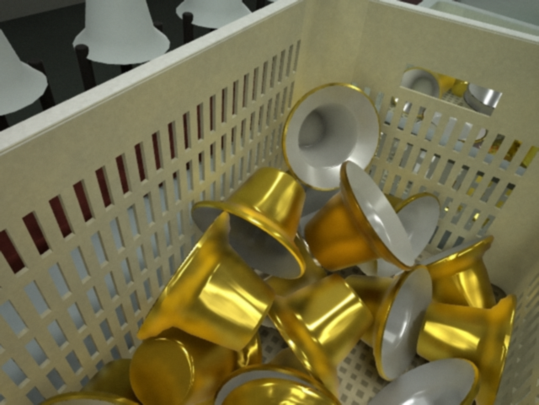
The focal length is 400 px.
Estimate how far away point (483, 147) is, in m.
0.369
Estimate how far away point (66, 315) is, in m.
0.247
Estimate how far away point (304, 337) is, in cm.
28.8
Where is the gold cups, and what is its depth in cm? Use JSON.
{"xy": [221, 294], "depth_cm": 25.4}
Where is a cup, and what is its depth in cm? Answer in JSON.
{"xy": [328, 132], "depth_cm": 44.0}
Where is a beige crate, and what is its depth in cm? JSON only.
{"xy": [398, 35], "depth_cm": 35.3}
